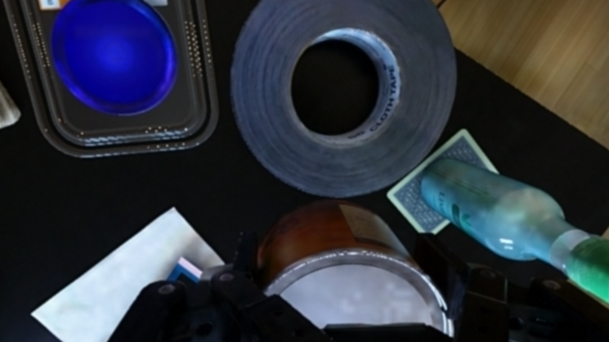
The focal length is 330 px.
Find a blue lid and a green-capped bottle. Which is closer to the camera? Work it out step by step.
Blue lid: at (112, 37), depth ~ 24.3 cm
Green-capped bottle: at (476, 207), depth ~ 21.3 cm
Depths: 21.3 < 24.3
Answer: green-capped bottle
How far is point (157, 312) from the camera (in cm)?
9.4
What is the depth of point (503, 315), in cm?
8.9
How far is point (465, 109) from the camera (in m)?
0.286
